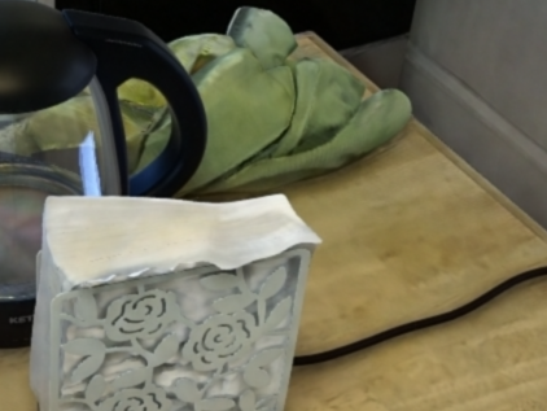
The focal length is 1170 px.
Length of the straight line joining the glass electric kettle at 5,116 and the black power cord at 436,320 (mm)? 359 mm
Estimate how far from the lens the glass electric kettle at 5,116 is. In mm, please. Somewhere near 698 mm.
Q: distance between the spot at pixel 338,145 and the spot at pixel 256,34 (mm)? Estimated: 127 mm.
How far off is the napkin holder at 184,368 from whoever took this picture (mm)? Approximately 716 mm.
